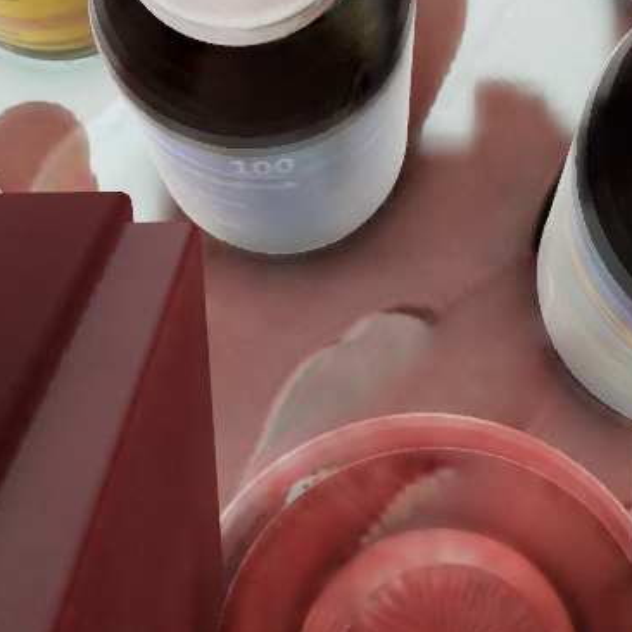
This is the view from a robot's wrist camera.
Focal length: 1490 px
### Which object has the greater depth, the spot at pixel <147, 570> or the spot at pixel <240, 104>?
spot at pixel <240, 104>

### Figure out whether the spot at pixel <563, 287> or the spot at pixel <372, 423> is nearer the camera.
spot at pixel <372, 423>

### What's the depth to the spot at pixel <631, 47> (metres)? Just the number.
0.179

